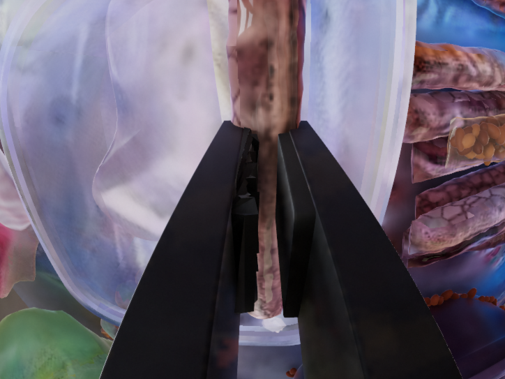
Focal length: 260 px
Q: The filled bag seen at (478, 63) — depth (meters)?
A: Roughly 0.076 meters.
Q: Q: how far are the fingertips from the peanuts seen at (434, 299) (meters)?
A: Roughly 0.198 meters.
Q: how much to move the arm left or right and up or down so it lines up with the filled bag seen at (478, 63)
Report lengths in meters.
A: 0.091 meters right; 0.043 meters up.
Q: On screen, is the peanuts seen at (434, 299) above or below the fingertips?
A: Below.
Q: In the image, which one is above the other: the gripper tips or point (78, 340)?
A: The gripper tips.
